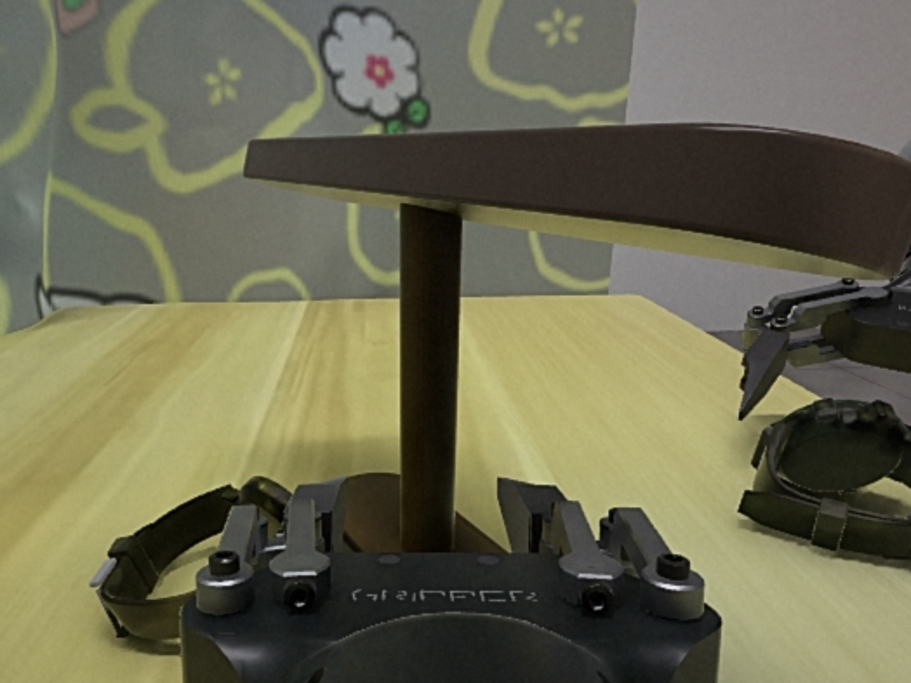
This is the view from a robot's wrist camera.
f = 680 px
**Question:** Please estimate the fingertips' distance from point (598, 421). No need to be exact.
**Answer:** 7 in

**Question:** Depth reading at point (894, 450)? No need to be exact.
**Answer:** 11 in

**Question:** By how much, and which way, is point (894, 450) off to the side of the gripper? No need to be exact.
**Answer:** right by 8 in

